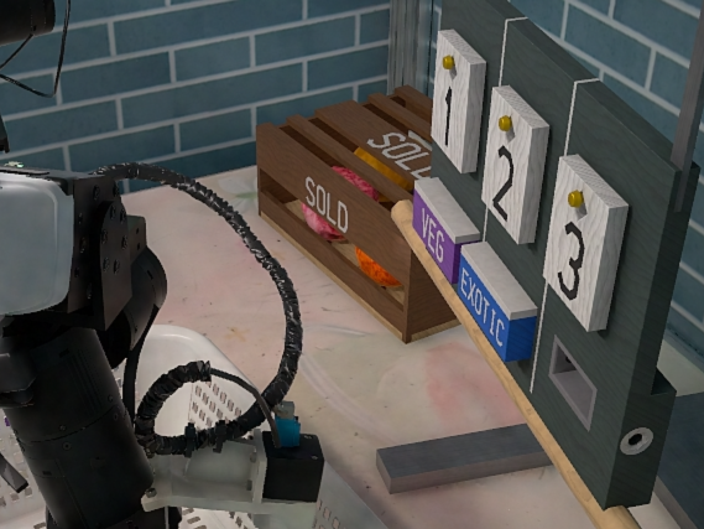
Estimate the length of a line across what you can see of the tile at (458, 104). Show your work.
Real size ≈ 7.2 cm
Edges: (454, 165), (463, 38)
Size in pixels = √((463 - 454)² + (165 - 38)²) = 127 px
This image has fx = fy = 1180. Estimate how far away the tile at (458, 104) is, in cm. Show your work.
Depth = focal length × real size / size in pixels = 1180 × 7.2 / 127 = 66.9 cm
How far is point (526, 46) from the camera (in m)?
0.606
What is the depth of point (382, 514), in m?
0.850
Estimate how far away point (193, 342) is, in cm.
84.3
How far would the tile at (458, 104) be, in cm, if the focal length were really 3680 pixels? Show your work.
Depth = focal length × real size / size in pixels = 3680 × 7.2 / 127 = 208.6 cm
